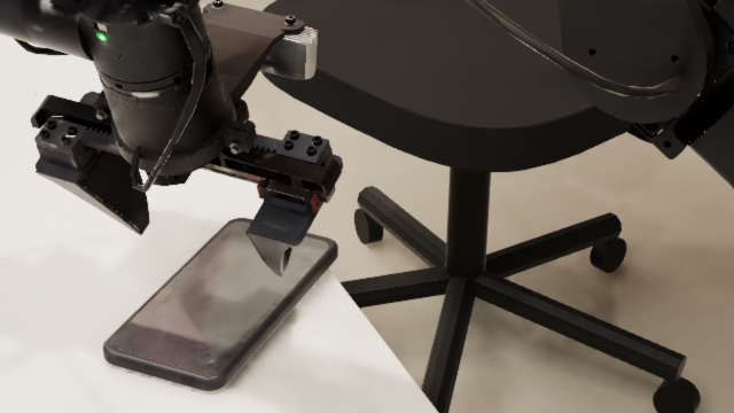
The phone @ x=189, y=332 has a depth from the camera of 2.9 feet.
In camera coordinates, the spot at pixel x=595, y=100 has a depth of 2.0 feet.
Between the spot at pixel x=416, y=396 and the spot at pixel x=280, y=99, the one that comes first in depth is the spot at pixel x=416, y=396.
Comparing how far the spot at pixel x=604, y=272 and the spot at pixel x=162, y=99 are from the camera, the farther is the spot at pixel x=604, y=272.
Of the spot at pixel x=384, y=296 and the spot at pixel x=430, y=216, the more remote from the camera is the spot at pixel x=430, y=216.
The 3D distance between the spot at pixel x=604, y=272 and the phone @ x=189, y=332 comes to 5.1 feet.
